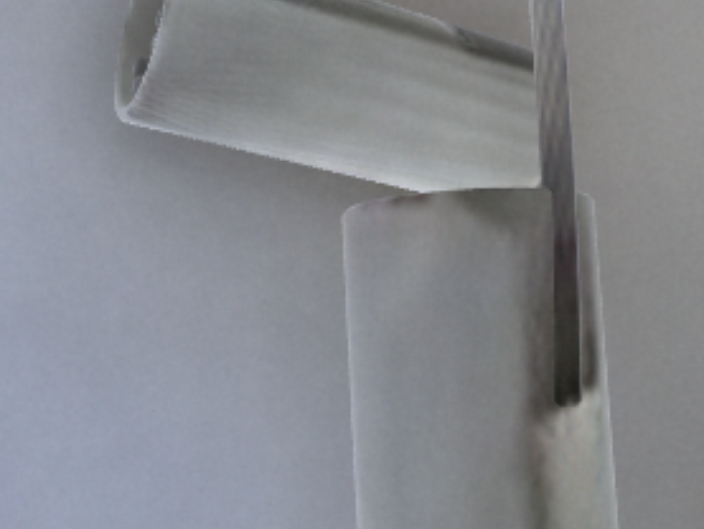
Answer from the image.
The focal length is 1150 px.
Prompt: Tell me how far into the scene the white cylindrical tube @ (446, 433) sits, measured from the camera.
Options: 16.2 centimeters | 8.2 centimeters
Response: 8.2 centimeters

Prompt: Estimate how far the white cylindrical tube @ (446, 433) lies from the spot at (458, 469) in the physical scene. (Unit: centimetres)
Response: 0.3 centimeters.

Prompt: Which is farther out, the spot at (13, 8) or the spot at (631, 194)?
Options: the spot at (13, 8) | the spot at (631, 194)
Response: the spot at (631, 194)

